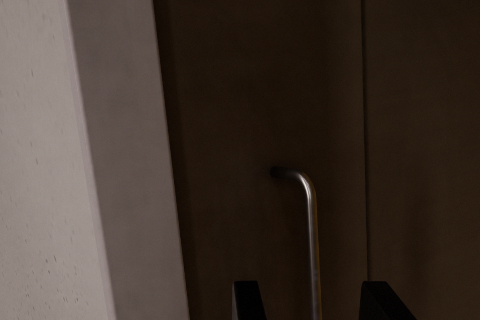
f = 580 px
**Question:** Is point [418, 95] to the gripper's left or to its right?
**Answer:** Right

**Question:** What vertical correction in the tool frame aligns the tool tip with point [418, 95]?
**Answer:** Up 4.4 centimetres

**Question:** how far away is point [418, 95] from the camera in this shot
**Answer:** Around 38.8 centimetres

